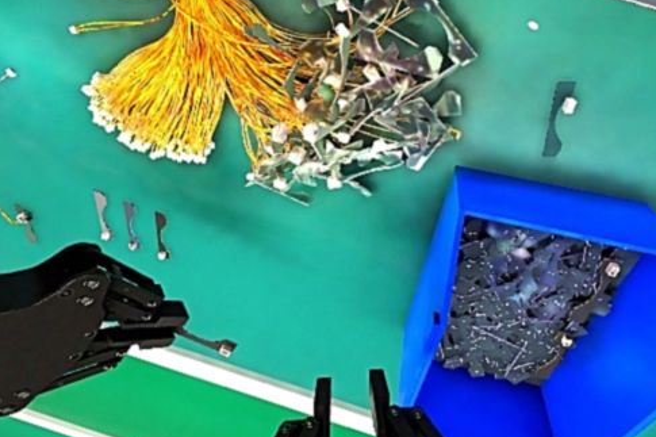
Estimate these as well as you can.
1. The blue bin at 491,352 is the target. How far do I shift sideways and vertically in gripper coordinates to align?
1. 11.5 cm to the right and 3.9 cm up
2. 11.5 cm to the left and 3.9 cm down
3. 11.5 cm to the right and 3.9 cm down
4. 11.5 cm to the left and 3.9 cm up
3. 11.5 cm to the right and 3.9 cm down
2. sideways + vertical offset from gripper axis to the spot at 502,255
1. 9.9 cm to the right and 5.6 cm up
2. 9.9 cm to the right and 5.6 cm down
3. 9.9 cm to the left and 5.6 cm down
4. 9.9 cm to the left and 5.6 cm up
1. 9.9 cm to the right and 5.6 cm up
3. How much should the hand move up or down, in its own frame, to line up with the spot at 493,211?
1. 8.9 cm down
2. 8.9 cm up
2. 8.9 cm up
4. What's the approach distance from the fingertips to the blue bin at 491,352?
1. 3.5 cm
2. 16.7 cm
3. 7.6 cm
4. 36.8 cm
3. 7.6 cm
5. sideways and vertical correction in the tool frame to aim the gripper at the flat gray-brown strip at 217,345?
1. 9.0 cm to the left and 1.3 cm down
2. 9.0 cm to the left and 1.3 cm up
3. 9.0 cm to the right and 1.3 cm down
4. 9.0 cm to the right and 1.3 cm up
1. 9.0 cm to the left and 1.3 cm down
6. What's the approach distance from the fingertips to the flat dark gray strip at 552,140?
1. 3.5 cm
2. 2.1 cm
1. 3.5 cm
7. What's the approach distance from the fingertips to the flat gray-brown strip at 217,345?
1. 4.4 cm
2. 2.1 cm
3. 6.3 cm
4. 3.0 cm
3. 6.3 cm
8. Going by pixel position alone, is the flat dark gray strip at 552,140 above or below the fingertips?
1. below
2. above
2. above
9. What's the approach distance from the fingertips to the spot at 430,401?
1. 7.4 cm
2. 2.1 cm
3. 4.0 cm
1. 7.4 cm
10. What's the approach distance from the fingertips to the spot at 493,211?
1.3 cm.
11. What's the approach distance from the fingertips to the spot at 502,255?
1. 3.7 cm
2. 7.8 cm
1. 3.7 cm
